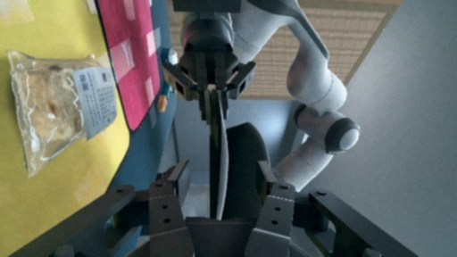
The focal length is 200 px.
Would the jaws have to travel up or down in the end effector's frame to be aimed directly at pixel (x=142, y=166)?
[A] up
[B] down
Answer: [B] down
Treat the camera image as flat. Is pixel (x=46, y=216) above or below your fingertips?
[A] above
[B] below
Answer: [B] below
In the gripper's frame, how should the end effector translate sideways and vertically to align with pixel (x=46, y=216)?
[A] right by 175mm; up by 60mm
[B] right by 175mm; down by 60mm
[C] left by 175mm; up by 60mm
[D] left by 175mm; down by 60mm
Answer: [D] left by 175mm; down by 60mm
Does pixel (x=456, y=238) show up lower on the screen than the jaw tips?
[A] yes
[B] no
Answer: [A] yes
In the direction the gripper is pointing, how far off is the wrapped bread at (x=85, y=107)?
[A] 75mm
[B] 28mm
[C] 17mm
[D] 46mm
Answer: [D] 46mm
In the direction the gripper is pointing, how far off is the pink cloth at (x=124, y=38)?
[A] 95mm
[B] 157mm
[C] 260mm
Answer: [C] 260mm
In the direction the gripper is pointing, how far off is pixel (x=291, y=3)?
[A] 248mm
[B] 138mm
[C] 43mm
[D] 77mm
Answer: [A] 248mm
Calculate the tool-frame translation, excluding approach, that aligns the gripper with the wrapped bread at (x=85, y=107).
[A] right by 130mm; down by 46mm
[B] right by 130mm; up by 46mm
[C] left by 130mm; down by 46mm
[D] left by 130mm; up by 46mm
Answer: [D] left by 130mm; up by 46mm
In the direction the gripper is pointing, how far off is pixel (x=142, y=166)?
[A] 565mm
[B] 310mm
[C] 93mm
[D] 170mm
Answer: [B] 310mm
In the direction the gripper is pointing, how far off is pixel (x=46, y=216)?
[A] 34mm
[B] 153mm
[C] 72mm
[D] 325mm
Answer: [A] 34mm
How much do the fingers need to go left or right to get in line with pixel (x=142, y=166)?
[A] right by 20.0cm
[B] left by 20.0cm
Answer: [B] left by 20.0cm
